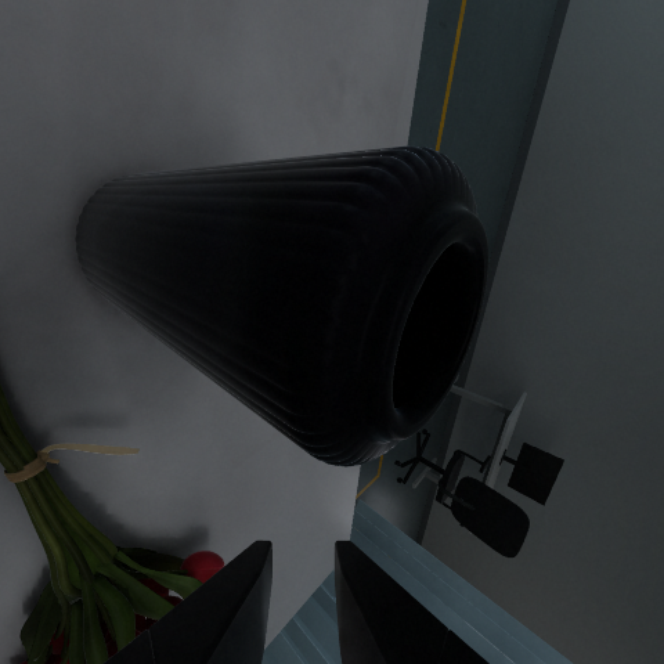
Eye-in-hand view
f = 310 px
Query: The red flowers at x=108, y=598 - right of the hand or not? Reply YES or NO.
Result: NO
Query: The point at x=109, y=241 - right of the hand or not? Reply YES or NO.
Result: NO
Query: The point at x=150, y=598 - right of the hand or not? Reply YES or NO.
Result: NO
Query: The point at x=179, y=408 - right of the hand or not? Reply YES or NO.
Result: NO
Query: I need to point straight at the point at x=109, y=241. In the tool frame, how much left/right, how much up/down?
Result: left by 8.5 centimetres; up by 9.0 centimetres
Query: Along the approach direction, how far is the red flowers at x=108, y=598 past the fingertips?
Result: 12.2 centimetres
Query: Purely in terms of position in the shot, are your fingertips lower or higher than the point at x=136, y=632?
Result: higher
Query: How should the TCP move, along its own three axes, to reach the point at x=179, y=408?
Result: left by 10.9 centimetres; down by 2.1 centimetres; forward by 18.4 centimetres
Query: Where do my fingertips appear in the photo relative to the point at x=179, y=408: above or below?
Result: below
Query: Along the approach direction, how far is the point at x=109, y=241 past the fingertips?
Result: 6.4 centimetres
